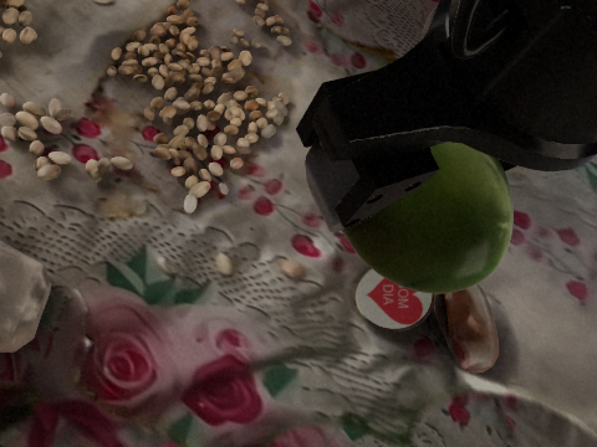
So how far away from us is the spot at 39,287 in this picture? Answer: The spot at 39,287 sits about 305 millimeters away.
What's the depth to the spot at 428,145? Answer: The spot at 428,145 sits about 234 millimeters away.
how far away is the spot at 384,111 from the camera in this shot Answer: Roughly 217 millimeters from the viewpoint.
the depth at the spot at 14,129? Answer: Depth: 349 millimeters.
